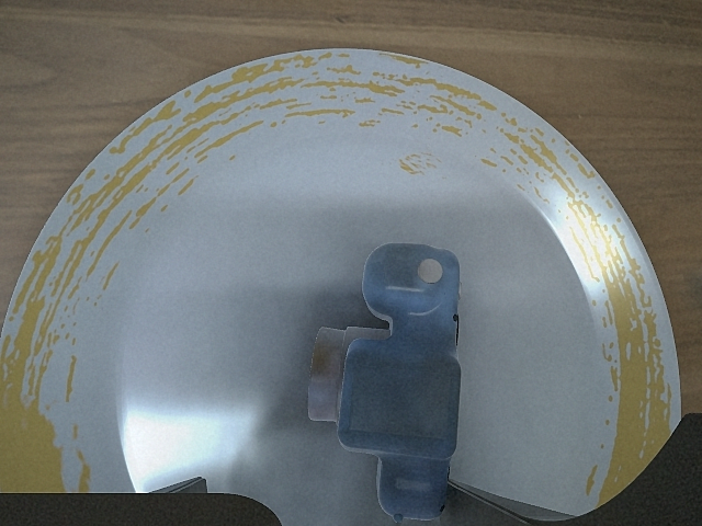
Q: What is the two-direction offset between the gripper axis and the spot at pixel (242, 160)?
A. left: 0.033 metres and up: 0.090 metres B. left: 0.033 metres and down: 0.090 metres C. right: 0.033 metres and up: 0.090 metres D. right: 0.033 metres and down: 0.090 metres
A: A
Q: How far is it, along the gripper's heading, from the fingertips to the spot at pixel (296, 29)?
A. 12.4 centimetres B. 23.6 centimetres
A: A
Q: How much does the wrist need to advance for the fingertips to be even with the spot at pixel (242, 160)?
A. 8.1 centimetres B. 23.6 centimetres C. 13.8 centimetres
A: A
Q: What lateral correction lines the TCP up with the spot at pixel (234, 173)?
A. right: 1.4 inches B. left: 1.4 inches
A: B
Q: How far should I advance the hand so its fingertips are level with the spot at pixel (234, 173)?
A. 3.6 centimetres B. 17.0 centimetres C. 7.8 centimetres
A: C
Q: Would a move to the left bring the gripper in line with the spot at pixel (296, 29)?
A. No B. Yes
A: B
